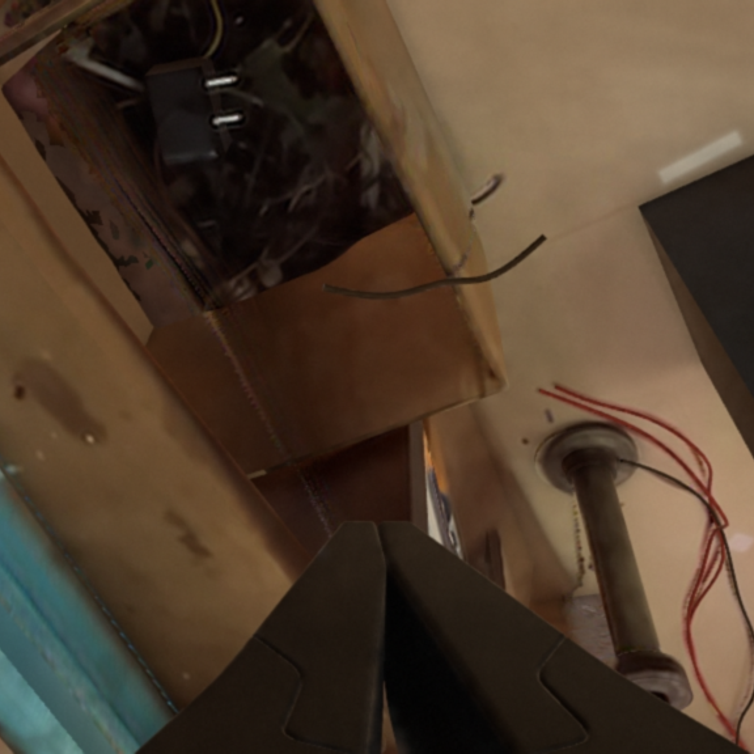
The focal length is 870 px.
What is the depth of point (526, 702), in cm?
6.2
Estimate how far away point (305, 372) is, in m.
0.495
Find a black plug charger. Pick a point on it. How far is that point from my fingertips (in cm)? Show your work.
Where the fingertips would meet: pixel (372, 561), depth ≈ 10.9 cm
Black plug charger: pixel (190, 134), depth ≈ 44.5 cm
Ahead = object depth - fingertip depth = 44.5 - 10.9 = 33.6 cm
Right of the fingertips ≈ -5.0 cm
Down from the fingertips ≈ -14.8 cm
Distance = √(ahead² + right² + down²) = √(33.6² + (-5.0)² + (-14.8)²) = 37.1 cm
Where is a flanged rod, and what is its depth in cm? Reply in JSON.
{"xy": [630, 617], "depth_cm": 54.9}
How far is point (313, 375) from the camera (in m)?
0.488
